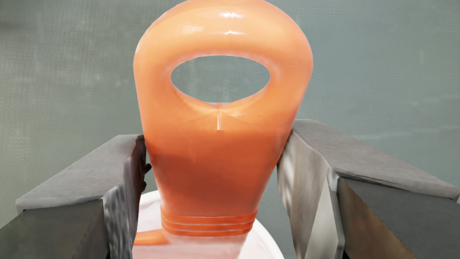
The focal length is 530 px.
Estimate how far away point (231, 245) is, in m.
0.134
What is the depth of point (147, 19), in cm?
38.0
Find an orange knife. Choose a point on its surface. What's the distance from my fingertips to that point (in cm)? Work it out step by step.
Where the fingertips would meet: at (213, 148), depth ≈ 10.2 cm
Orange knife: at (221, 168), depth ≈ 9.7 cm
Forward = object depth - fingertip depth = 9.7 - 10.2 = -0.5 cm
Right of the fingertips ≈ 0.1 cm
Down from the fingertips ≈ 0.3 cm
Total distance = √(forward² + right² + down²) = √((-0.5)² + 0.1² + 0.3²) = 0.6 cm
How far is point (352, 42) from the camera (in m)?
0.377
